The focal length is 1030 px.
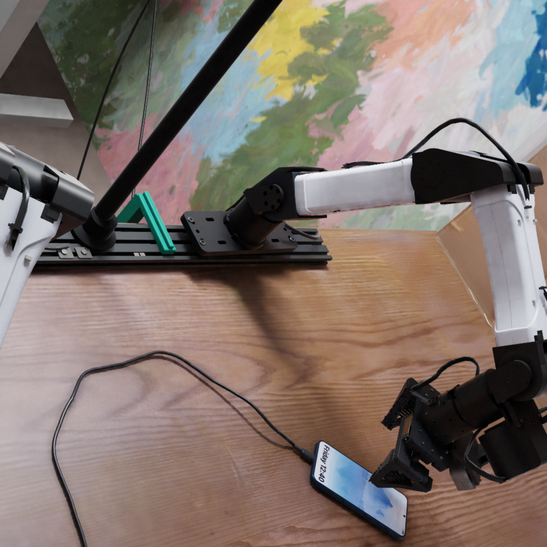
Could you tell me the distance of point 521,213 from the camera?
1163 millimetres

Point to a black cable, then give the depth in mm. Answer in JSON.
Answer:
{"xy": [80, 376], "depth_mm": 1193}

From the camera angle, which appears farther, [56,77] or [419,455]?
[56,77]

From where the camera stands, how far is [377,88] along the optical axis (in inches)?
81.52

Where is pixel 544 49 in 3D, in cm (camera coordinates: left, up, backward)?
(-47.8, 39.5, -181.3)

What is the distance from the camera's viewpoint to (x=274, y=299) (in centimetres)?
151.1

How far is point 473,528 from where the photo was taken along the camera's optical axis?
4.835 feet

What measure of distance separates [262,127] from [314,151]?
16.9cm

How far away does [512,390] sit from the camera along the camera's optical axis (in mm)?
1153

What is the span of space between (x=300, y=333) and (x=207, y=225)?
21.2cm

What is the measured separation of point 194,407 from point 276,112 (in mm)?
1122

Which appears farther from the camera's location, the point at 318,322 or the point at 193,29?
the point at 193,29

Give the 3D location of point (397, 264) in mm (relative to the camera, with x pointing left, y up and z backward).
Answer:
(-216, 16, -1784)

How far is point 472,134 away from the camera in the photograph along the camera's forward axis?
6.293ft

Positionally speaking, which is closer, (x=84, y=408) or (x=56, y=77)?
(x=84, y=408)

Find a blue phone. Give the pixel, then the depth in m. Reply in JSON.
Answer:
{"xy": [344, 471], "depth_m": 1.365}

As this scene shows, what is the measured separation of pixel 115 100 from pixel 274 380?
57.40 inches

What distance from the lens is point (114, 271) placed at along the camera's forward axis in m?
1.340

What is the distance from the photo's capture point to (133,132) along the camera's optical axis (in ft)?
8.586
